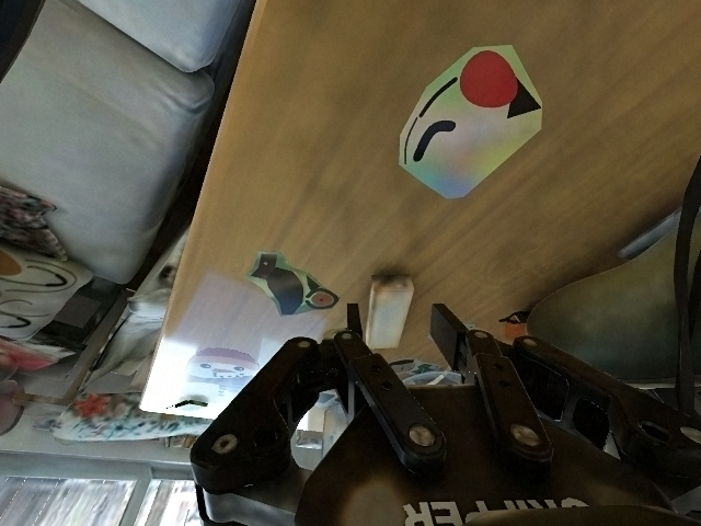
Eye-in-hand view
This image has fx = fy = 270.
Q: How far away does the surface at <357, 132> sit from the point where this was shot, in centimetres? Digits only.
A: 11.6
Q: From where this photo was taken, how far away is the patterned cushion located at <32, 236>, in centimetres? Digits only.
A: 71.1
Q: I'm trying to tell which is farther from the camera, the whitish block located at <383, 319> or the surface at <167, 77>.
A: surface at <167, 77>
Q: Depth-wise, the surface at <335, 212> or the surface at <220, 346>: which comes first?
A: surface at <335, 212>
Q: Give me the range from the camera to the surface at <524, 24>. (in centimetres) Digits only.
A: 9.3
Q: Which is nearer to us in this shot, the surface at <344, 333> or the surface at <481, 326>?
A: surface at <344, 333>
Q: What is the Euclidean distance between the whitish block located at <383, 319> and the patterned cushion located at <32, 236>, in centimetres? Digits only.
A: 102.6
